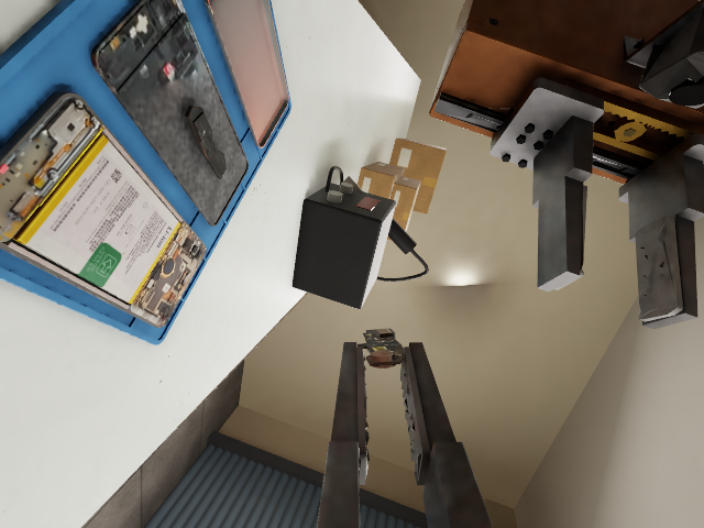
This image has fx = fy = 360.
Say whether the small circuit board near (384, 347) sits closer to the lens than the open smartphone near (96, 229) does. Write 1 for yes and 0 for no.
1
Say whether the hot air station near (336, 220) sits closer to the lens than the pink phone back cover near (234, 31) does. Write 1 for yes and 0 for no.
0
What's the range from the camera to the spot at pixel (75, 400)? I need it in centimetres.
Somewhere near 23.1 cm.
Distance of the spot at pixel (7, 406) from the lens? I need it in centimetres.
Depth: 18.8 cm.
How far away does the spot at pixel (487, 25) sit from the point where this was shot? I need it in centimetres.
About 14.1 cm.
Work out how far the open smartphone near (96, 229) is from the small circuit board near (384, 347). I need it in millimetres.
It's about 170 mm.
